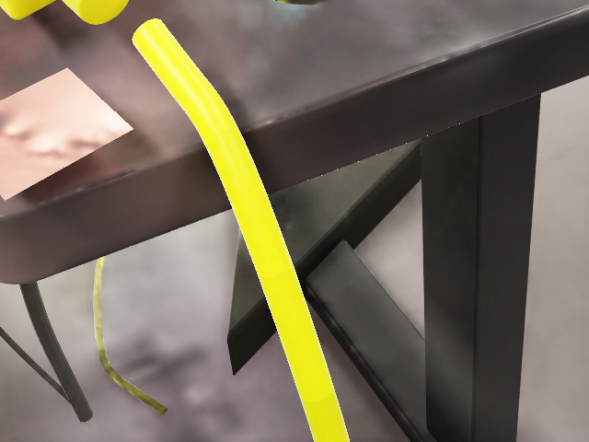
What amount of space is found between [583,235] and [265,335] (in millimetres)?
395

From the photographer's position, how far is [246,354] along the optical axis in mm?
1221

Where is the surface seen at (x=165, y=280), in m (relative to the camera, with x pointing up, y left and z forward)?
(-0.069, 0.151, 1.336)

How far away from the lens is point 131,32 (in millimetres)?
328

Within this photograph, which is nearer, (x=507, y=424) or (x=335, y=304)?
(x=507, y=424)

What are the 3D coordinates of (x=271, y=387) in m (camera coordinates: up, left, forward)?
(-0.176, 0.024, 1.208)

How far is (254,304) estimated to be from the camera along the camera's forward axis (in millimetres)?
1203

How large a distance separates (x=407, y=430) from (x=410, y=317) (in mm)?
165

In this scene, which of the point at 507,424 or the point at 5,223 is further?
the point at 507,424

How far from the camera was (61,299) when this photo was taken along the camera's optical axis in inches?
52.24

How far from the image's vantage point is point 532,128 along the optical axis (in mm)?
789

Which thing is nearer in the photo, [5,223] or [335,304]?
[5,223]

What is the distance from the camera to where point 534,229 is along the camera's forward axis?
53.07 inches

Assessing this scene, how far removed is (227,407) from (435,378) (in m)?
0.260

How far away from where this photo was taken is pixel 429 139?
84.6 centimetres

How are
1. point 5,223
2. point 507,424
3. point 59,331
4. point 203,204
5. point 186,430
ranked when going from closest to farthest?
point 5,223, point 203,204, point 507,424, point 186,430, point 59,331

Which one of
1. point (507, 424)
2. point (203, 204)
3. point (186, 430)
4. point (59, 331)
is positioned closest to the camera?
point (203, 204)

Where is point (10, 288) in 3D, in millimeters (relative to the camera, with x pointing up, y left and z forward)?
(-80, 335, 1347)

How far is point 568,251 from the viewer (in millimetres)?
1317

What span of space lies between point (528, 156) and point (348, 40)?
1.681 ft

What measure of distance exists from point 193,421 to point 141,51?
3.055 ft

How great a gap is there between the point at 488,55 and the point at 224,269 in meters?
1.045

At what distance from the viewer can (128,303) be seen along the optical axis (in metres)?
1.314
